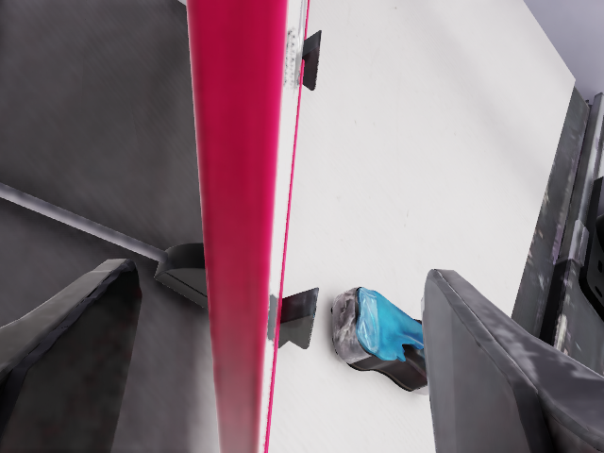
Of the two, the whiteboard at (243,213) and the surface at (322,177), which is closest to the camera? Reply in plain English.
The nearer to the camera, of the whiteboard at (243,213) and the surface at (322,177), is the whiteboard at (243,213).
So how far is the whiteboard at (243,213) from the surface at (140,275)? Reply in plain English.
The surface at (140,275) lies at a distance from the whiteboard at (243,213) of about 24.4 cm.
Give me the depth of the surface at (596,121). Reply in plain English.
The depth of the surface at (596,121) is 85.4 cm.
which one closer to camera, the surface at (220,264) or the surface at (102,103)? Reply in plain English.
Of the two, the surface at (220,264) and the surface at (102,103), the one nearest the camera is the surface at (220,264).
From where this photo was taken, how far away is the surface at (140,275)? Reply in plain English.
The image puts the surface at (140,275) at a depth of 29.0 cm.
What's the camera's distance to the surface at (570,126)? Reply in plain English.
The distance between the lens and the surface at (570,126) is 81.3 cm.
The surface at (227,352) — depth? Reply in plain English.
The surface at (227,352) appears at a camera distance of 7.3 cm.
